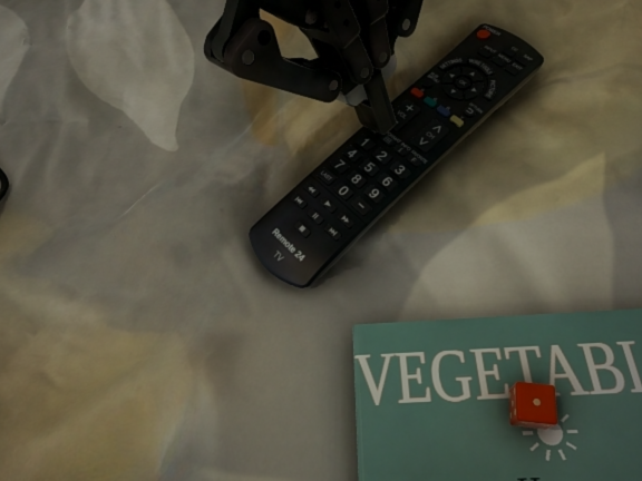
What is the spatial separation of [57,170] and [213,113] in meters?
0.112

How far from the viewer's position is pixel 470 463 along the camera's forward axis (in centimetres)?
19.6

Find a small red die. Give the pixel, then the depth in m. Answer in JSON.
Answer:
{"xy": [523, 411], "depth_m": 0.188}

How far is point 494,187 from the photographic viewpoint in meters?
0.277

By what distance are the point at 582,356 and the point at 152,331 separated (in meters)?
0.215

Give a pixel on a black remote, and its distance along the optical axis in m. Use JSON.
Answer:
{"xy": [363, 190], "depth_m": 0.278}

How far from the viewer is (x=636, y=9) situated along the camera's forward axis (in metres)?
0.303

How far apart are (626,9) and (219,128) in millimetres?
275

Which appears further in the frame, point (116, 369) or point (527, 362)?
point (116, 369)

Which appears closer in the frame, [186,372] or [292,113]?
[186,372]

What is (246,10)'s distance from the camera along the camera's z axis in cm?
19.3

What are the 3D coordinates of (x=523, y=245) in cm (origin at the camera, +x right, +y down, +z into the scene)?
(11.0, 0.3, 26.1)

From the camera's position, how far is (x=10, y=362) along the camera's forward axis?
285mm

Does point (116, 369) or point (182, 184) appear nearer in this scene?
point (116, 369)

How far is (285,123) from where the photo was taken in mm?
310

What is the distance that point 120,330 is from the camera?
274 millimetres

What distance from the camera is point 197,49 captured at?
14.75 inches

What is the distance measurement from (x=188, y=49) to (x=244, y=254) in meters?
0.188

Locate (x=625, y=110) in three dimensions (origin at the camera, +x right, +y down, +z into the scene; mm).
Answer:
(182, -77, 282)
